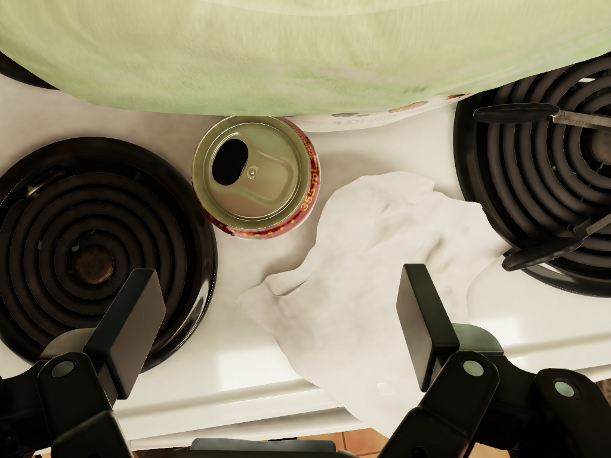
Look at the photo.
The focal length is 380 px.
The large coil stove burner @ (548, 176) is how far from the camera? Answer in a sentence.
That's 28.7 centimetres.

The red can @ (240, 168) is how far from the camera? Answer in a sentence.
That's 27.9 centimetres.

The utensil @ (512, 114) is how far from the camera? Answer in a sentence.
That's 26.3 centimetres.

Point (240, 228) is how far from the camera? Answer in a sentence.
That's 17.6 centimetres.

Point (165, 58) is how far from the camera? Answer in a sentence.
That's 10.4 centimetres.

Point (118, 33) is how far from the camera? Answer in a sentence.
That's 9.4 centimetres.

